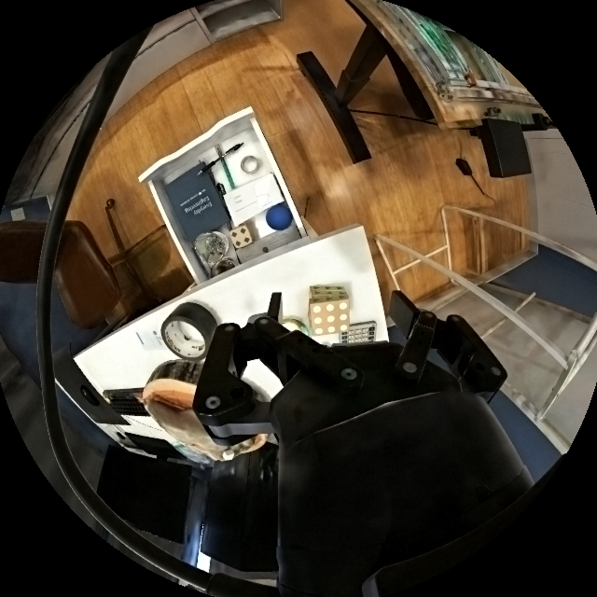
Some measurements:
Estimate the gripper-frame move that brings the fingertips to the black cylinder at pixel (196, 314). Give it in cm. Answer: left: 19.8, down: 9.5, forward: 12.6
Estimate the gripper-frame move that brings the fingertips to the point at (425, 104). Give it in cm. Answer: right: 22.5, up: 31.1, forward: 23.4
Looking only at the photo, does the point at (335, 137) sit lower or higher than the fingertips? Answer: higher
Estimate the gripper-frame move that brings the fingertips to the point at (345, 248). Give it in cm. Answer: right: 4.3, up: 0.1, forward: 16.2
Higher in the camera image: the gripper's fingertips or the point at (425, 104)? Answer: the point at (425, 104)
